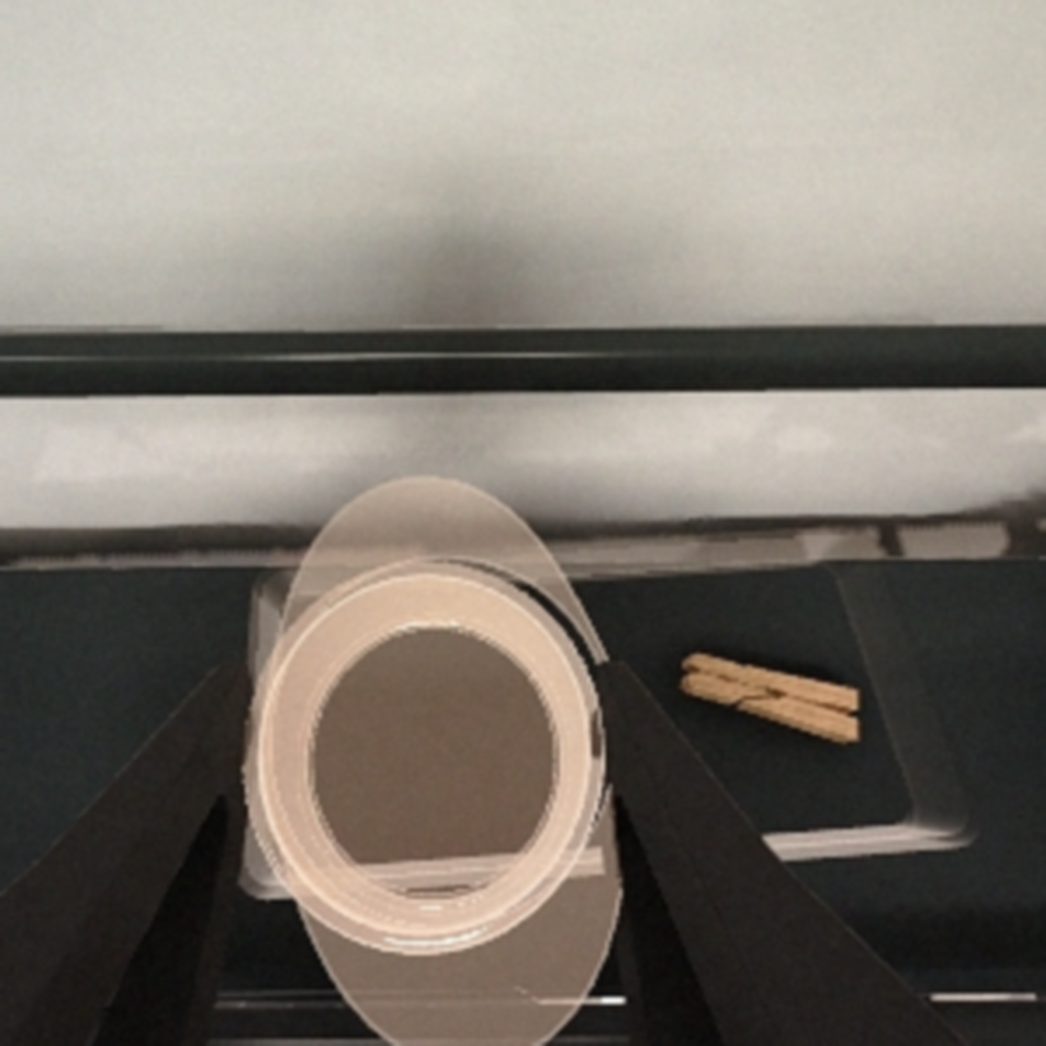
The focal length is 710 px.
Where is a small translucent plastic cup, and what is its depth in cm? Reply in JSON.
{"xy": [484, 764], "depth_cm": 8.6}
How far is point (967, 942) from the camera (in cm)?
14.3
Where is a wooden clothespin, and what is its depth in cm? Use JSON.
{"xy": [732, 683], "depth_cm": 16.0}
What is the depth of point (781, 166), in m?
0.108
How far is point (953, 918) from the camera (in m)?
0.145
